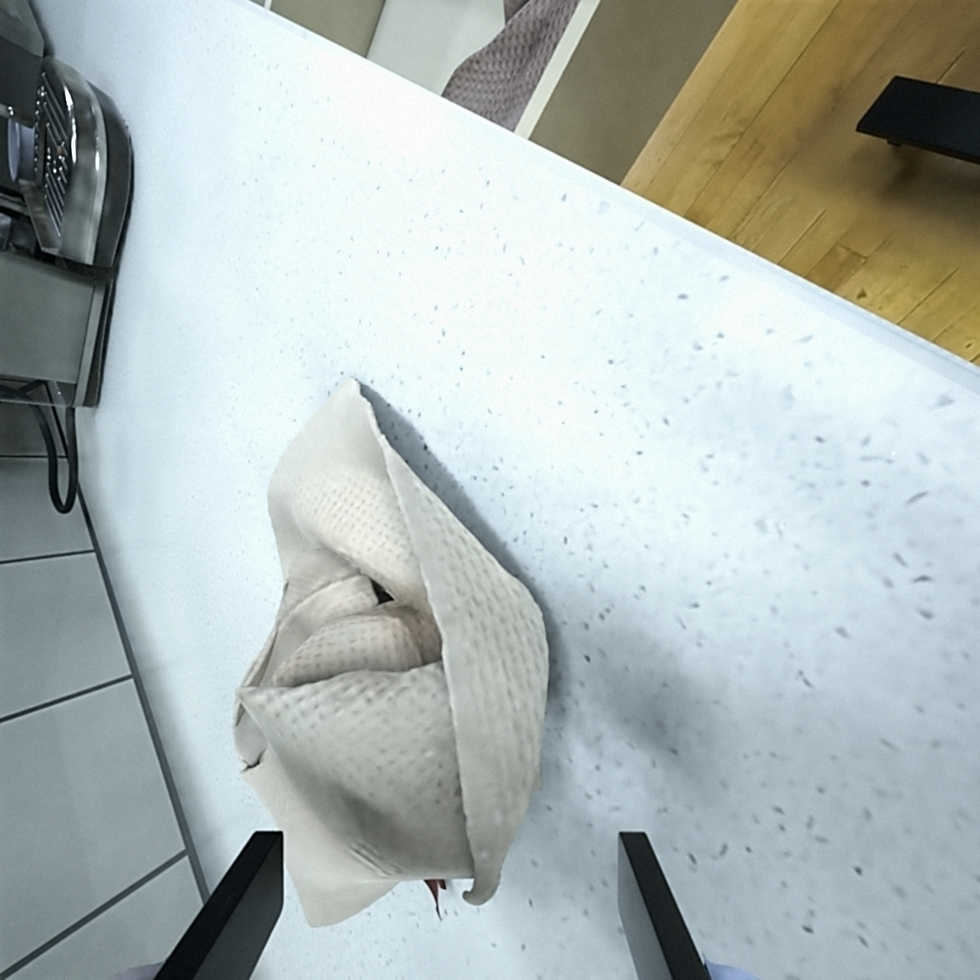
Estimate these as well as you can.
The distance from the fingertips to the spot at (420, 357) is 17.2 centimeters.
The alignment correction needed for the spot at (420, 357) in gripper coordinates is 2.2 centimeters to the left and 15.5 centimeters up.
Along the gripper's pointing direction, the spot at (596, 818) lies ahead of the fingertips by 3.0 centimeters.
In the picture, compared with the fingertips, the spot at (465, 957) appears lower.
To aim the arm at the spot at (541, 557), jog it 3.0 centimeters to the right and 6.9 centimeters up.
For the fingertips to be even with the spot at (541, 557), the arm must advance 3.9 centimeters.
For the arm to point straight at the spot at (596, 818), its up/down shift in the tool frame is 2.5 centimeters down.
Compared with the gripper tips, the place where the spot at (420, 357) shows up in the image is higher.
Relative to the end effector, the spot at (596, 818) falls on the right.
